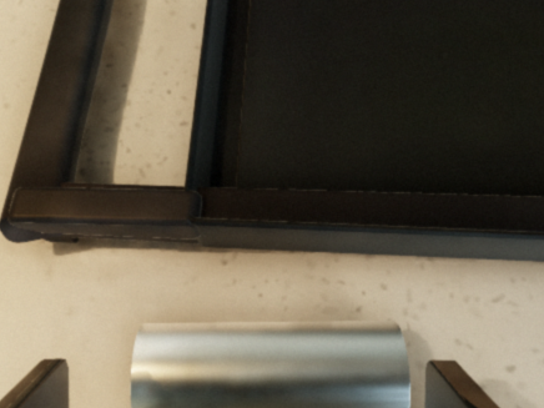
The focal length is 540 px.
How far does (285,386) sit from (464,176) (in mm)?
100

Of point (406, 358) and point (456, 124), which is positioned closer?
point (406, 358)

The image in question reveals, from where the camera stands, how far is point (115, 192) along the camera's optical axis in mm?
176

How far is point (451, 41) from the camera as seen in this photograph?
222 millimetres

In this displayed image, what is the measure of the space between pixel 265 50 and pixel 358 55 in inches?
1.48

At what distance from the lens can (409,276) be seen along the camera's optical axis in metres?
0.200

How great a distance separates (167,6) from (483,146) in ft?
0.501

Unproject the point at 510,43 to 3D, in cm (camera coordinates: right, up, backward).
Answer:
(9.6, 6.5, -22.2)

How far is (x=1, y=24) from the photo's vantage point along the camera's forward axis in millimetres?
246

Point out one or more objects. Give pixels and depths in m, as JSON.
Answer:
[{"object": "small silver cylinder", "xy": [270, 369], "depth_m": 0.156}]

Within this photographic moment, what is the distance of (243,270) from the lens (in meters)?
0.200

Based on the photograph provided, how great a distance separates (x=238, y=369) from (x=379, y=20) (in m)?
0.152

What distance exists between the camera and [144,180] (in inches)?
8.44

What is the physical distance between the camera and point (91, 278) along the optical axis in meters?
0.198

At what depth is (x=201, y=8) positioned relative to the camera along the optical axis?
251mm

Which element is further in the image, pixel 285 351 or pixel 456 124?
pixel 456 124

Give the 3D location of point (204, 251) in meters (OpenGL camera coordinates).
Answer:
(-0.026, -0.018, -0.203)
